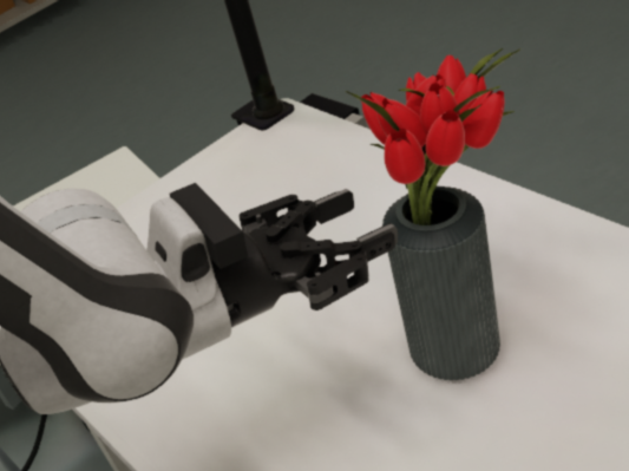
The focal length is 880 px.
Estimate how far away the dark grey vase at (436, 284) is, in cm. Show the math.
Actual size ≈ 9.3 cm
Edges: (396, 292), (491, 275)
Apparent size = √((491 − 396)² + (292 − 275)²) = 97 px
Depth = focal length × actual size ÷ apparent size = 880 × 9.3 ÷ 97 = 84.4 cm
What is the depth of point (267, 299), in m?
0.738
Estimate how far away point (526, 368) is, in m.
0.899
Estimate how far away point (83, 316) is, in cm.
54.7
